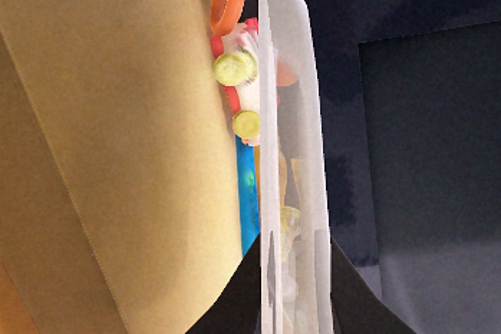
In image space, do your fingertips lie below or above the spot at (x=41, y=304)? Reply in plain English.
The fingertips appear above the spot at (x=41, y=304) in the shot.

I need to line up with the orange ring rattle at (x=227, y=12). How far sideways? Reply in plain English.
Probably 4.0 cm to the left.

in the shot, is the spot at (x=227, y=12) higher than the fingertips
Yes.

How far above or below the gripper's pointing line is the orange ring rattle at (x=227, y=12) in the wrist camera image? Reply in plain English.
0.5 cm up in the tool frame.

